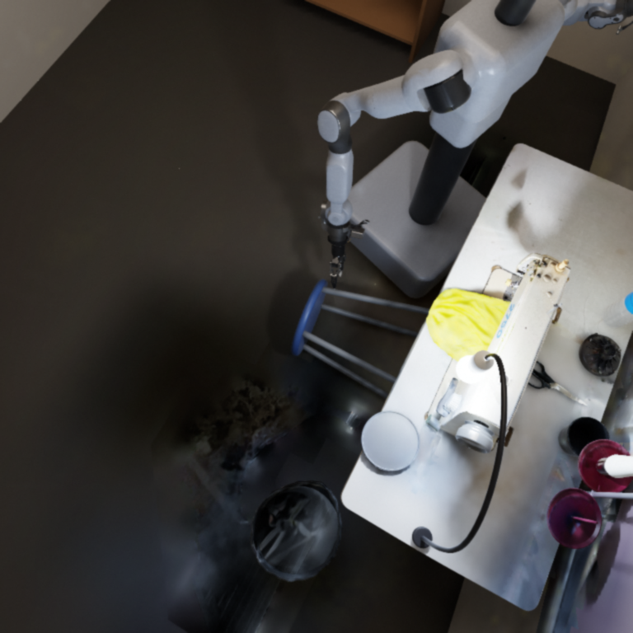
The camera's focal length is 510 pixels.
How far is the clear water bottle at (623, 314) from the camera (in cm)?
131.8
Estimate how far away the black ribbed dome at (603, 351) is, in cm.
135.2
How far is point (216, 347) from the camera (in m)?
2.15
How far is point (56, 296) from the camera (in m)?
2.22
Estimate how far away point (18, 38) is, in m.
2.37
